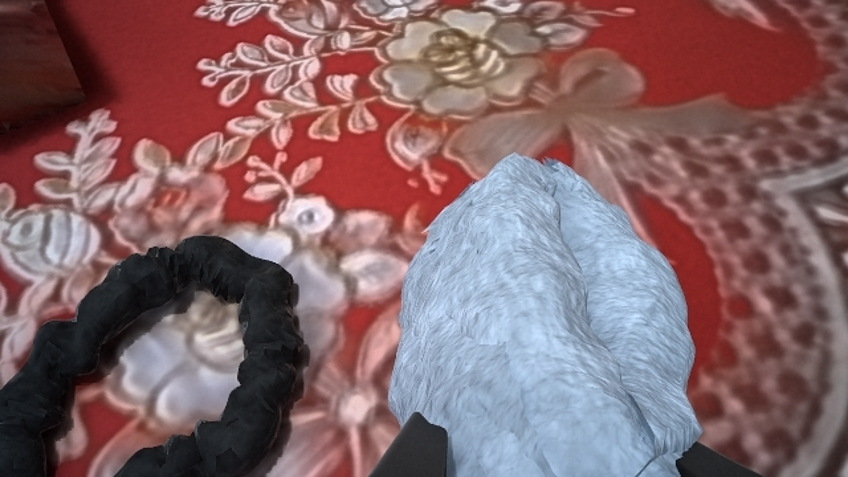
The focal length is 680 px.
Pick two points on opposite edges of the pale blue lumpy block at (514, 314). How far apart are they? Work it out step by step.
True size ≈ 4.5 cm
Opposite edges: (399, 314), (687, 314)
Apparent size = 687 - 399 = 288 px
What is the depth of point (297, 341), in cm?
14.8
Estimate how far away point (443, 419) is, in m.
0.082
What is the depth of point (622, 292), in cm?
10.3
